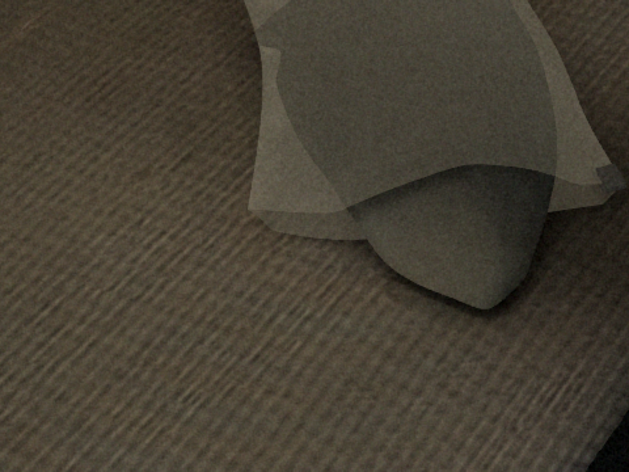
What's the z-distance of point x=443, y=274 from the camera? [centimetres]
Around 79.1 centimeters

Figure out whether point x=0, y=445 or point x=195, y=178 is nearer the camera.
Point x=0, y=445

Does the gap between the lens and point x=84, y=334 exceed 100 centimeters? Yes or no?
No

